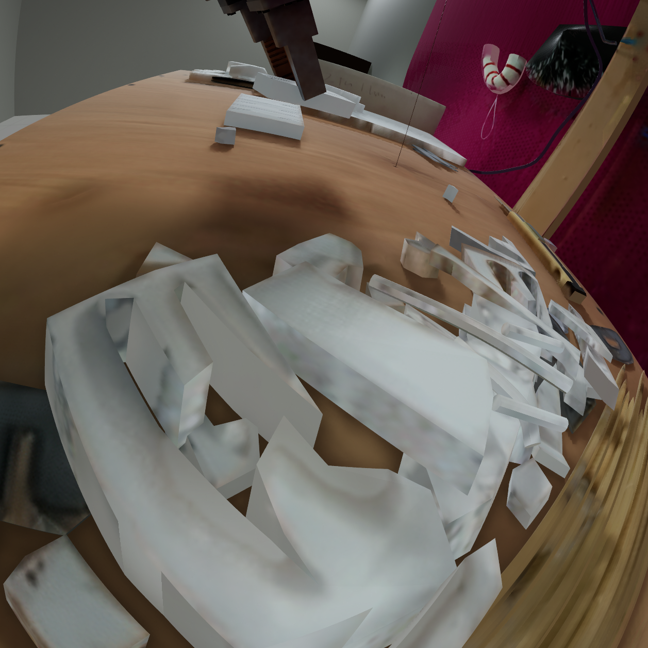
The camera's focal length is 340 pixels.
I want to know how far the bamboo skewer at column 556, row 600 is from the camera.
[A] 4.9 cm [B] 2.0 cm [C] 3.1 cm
A
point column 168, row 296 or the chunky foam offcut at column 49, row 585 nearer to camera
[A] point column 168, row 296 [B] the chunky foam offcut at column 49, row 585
B
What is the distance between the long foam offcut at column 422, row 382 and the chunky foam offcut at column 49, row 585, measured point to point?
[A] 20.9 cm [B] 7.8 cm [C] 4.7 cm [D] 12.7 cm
B
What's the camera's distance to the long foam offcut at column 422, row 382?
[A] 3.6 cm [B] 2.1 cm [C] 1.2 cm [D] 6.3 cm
D
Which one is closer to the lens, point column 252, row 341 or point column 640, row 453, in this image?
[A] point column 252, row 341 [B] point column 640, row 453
A
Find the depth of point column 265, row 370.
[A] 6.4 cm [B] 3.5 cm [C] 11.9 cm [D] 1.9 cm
A
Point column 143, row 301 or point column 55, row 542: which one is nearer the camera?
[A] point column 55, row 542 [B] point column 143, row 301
A
